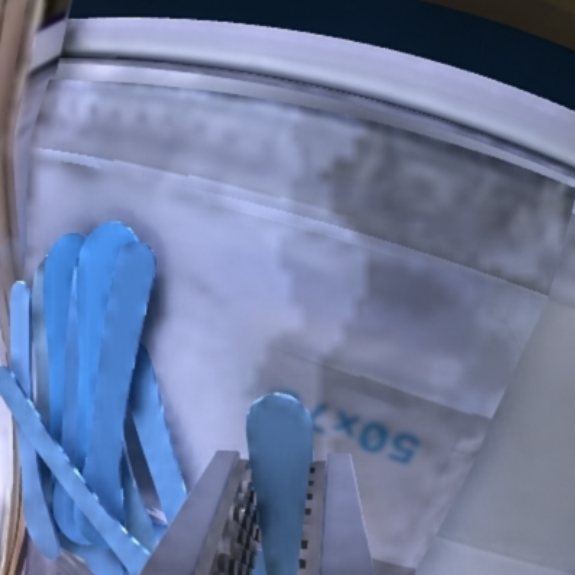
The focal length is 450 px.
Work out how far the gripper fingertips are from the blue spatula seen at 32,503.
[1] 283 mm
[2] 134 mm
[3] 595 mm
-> [2]
